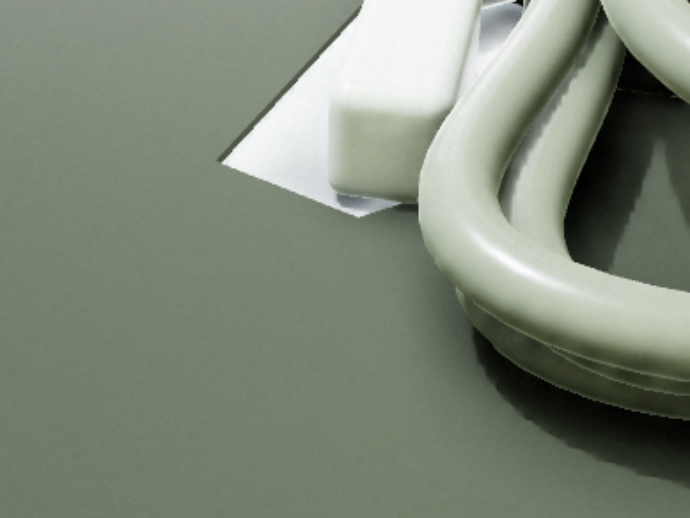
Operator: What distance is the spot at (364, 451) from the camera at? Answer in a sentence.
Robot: It's about 5 inches away.
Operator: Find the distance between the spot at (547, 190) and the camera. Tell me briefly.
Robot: Somewhere near 5 inches.
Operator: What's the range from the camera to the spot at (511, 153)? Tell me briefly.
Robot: About 5 inches from the camera.
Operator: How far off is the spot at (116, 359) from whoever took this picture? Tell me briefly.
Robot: About 5 inches.
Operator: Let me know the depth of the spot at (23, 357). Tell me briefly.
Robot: Depth: 5 inches.
